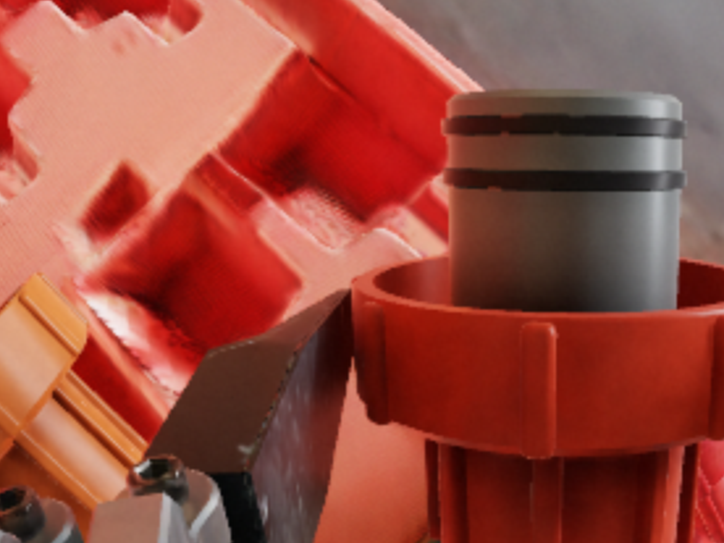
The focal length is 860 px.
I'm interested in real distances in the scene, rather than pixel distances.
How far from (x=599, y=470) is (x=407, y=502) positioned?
0.341 feet

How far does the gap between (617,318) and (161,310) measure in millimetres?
178

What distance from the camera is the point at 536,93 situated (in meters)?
0.10

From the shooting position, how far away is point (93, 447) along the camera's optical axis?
183 millimetres

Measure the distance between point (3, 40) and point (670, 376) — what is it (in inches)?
8.76

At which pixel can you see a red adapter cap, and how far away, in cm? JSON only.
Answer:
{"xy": [507, 358], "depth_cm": 9.4}

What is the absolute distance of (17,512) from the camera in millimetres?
66

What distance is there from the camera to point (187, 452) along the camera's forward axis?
0.262 ft

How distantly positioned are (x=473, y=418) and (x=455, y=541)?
0.03m

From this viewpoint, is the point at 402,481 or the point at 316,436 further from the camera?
the point at 402,481

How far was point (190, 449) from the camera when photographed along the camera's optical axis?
80 mm

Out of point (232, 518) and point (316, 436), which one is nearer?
point (232, 518)

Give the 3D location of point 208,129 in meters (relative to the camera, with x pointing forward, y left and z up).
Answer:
(0.231, 0.042, 0.039)

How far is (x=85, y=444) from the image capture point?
18.1 cm

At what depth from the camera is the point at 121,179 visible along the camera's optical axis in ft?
0.76

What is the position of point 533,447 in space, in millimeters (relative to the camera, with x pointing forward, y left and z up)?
(93, -19, -20)

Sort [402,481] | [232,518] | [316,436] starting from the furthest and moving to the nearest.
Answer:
[402,481]
[316,436]
[232,518]

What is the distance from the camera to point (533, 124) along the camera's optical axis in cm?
10.2
